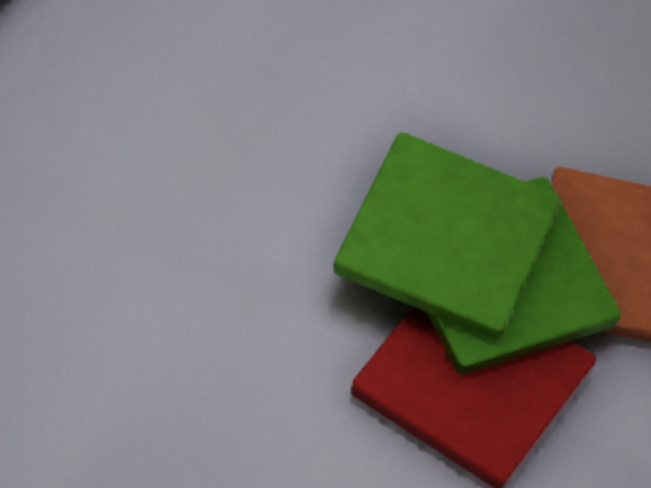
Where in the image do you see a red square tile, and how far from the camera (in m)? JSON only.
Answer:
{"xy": [496, 414], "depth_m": 0.367}

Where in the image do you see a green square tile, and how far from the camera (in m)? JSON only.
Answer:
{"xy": [473, 260], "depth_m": 0.373}

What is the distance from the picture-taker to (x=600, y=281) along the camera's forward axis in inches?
14.84

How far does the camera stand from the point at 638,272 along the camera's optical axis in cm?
38.3

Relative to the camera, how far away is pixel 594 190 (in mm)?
390

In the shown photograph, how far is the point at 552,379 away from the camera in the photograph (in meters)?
0.37

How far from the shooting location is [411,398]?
0.37m

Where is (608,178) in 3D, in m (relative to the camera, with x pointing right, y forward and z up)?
(0.042, 0.391, 0.010)

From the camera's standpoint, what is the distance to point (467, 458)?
1.189 ft

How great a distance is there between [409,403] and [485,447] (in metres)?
0.01

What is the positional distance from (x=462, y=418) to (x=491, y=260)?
2.3cm

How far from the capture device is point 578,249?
1.246 feet

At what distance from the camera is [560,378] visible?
0.37 meters

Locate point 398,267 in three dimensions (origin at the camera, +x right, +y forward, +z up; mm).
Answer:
(10, 371, -3)
